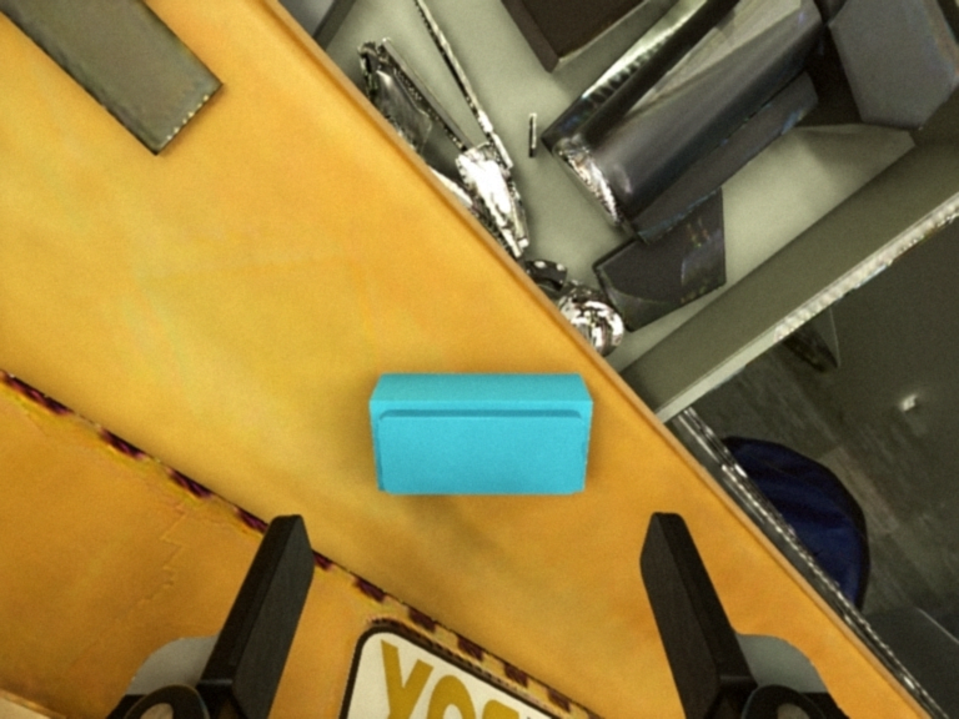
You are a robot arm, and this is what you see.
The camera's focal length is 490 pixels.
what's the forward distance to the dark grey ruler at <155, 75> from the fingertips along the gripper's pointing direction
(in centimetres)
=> 5.1 centimetres
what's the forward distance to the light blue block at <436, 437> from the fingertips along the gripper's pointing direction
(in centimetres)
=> 1.5 centimetres
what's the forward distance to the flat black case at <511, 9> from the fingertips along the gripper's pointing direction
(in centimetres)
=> 20.0 centimetres
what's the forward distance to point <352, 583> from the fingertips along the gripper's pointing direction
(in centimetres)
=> 2.3 centimetres
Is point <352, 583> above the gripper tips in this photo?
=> no
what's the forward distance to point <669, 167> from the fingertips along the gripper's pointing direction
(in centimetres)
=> 15.3 centimetres
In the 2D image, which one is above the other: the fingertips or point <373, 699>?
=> the fingertips
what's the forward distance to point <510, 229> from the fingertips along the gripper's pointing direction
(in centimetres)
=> 18.0 centimetres
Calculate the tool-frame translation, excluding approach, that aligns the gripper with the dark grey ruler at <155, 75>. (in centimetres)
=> left by 8.0 centimetres and up by 9.6 centimetres
